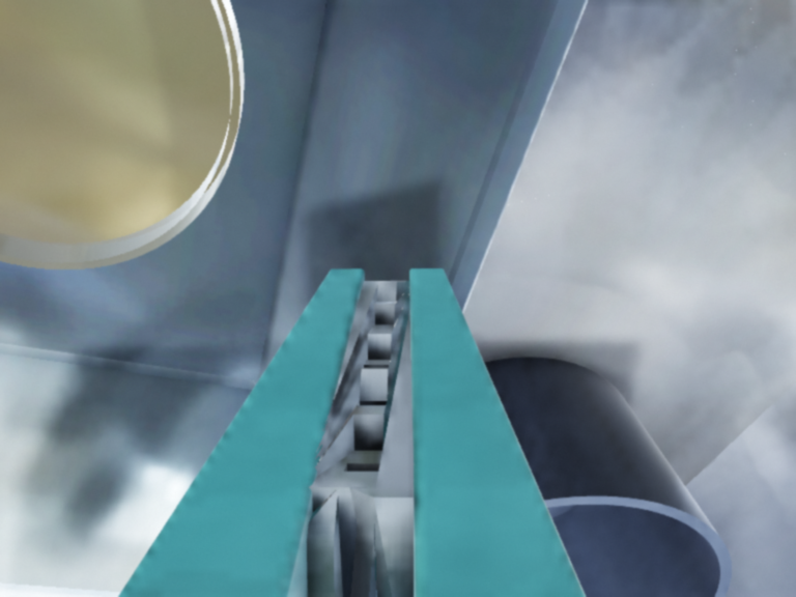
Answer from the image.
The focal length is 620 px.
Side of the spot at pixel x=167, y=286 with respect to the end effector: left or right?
left
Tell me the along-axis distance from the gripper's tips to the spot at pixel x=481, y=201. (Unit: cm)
2.8
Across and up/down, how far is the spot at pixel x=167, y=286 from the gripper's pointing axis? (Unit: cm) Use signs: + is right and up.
-6.1, -1.7
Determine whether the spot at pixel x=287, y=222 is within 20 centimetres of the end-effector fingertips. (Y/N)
Y.
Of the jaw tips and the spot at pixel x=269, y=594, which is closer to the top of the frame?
The jaw tips.
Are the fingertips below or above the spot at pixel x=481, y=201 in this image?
Below.
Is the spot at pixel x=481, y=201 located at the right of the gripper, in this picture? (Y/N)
Y.
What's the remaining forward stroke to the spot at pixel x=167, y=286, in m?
0.087
